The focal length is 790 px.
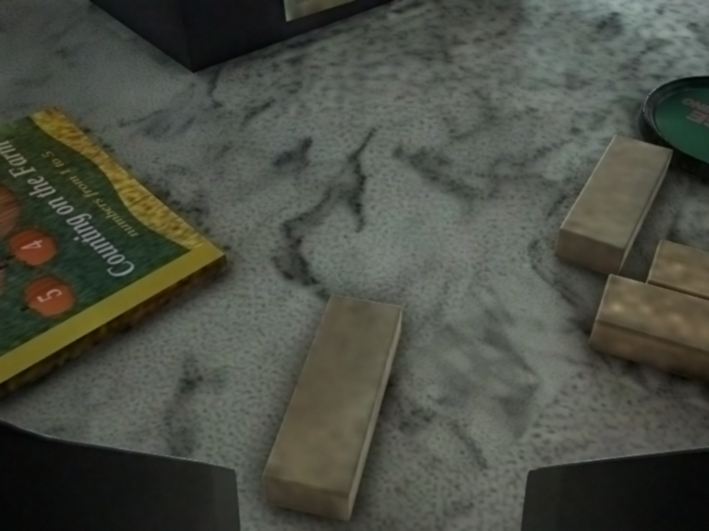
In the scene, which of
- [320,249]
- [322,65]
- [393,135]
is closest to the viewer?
[320,249]

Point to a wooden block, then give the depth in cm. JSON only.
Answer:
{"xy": [353, 380], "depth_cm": 24.6}

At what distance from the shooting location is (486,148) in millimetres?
366

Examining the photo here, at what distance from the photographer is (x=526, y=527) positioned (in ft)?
0.350

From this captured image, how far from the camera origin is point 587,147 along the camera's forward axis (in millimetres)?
367

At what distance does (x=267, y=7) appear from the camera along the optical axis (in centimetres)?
42.5

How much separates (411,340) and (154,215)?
117 mm

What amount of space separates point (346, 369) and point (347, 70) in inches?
8.62

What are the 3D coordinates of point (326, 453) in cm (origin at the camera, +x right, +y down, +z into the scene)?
(-0.8, 5.4, 22.7)

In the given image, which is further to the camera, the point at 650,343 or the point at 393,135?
the point at 393,135

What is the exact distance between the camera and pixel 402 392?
0.262 meters

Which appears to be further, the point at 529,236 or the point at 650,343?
the point at 529,236

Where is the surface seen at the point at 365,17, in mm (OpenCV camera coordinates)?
(6, -147, 467)

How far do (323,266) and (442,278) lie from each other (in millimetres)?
46

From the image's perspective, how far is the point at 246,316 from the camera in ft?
0.942

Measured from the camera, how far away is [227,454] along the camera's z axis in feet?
0.800

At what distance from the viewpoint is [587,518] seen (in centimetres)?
8.0

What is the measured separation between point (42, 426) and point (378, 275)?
129mm
